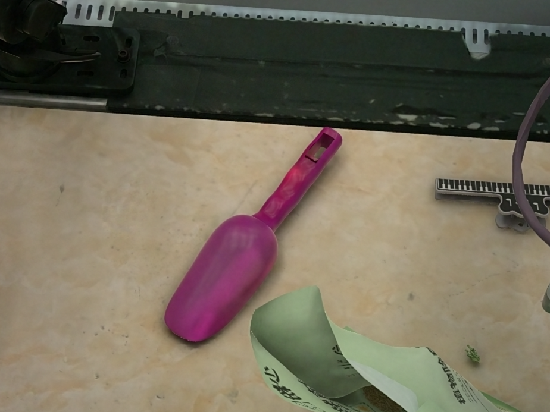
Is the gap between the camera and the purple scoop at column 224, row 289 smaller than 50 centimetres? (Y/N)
N
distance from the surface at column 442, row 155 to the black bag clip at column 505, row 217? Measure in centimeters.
8.3
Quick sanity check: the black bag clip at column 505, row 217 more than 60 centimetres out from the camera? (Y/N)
Y
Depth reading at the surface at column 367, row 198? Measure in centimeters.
111.8
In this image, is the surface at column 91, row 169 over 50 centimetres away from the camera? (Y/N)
Y
